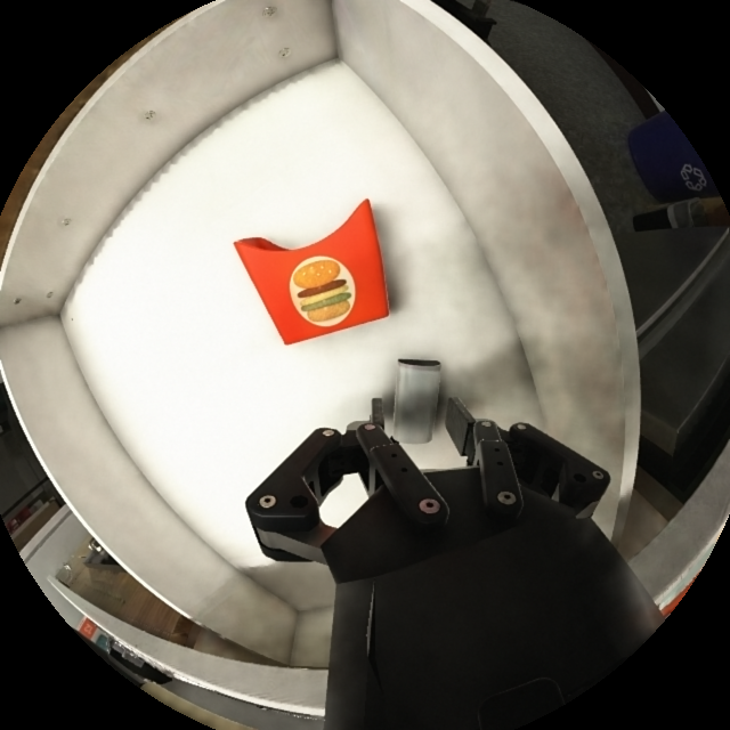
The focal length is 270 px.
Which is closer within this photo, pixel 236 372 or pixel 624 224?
pixel 236 372

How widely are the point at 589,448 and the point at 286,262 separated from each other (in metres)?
0.20

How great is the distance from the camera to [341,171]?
0.454 ft

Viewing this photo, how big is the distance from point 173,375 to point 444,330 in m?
0.20

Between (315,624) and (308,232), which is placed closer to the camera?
(308,232)

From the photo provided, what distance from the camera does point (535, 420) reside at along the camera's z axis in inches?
7.18

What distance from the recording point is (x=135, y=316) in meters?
0.16

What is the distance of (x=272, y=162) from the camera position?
135mm

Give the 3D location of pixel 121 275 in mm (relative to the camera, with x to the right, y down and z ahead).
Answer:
(-201, -74, 152)

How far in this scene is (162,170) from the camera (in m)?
0.13

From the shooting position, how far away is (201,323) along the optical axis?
0.537ft

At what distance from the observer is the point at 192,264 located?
0.501ft

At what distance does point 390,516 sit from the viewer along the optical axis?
73mm

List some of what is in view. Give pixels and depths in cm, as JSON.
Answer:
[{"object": "light grey flattened cylinder", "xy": [408, 418], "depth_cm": 16.4}]

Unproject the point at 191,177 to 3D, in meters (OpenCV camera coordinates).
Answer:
(-0.126, -0.136, 0.135)

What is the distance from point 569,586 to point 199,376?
0.22 m

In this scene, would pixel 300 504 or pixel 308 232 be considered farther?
pixel 308 232

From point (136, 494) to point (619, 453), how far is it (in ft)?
1.25
